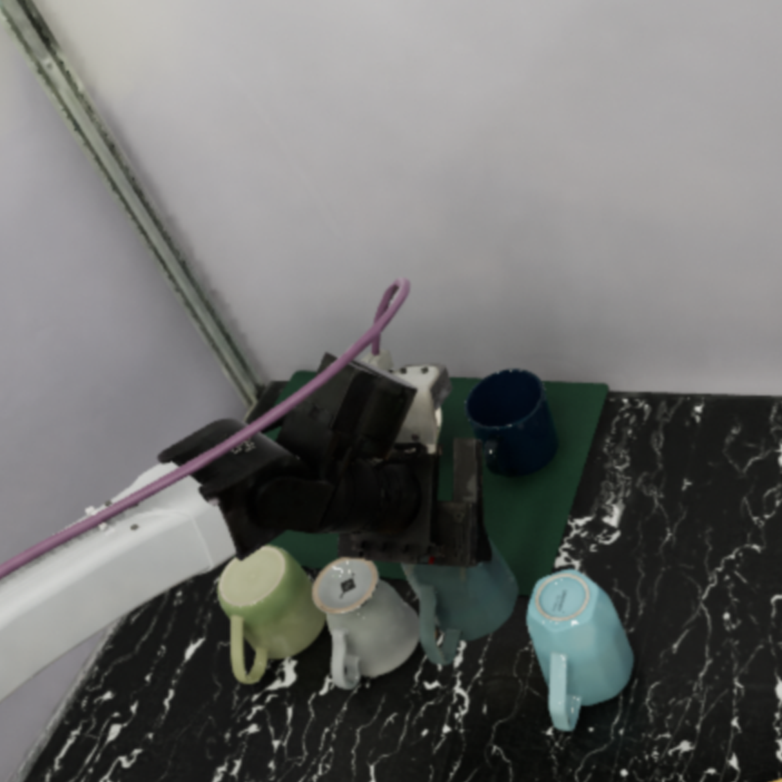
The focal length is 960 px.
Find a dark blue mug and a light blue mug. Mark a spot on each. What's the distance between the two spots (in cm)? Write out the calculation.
Dark blue mug: at (523, 410), depth ≈ 111.0 cm
Light blue mug: at (596, 648), depth ≈ 81.1 cm
Gap in the image plane ≈ 20.7 cm
Depth gap = 111.0 − 81.1 = 29.9 cm
Total distance = √(gap in the image plane² + depth gap²) = √(20.7² + 29.9²) = 36.4 cm
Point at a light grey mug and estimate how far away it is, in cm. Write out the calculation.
Pixel: (378, 648)
Opposite edges: (328, 627), (411, 607)
Span in the image = √((411 − 328)² + (627 − 607)²) = 85 px
Real span ≈ 8.6 cm
Distance = focal length × real span / span in the image = 960 × 8.6 / 85 = 97.1 cm
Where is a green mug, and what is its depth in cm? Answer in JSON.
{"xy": [254, 585], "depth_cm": 95.6}
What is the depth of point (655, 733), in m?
0.83
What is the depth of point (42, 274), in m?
1.04
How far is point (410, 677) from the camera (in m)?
0.94
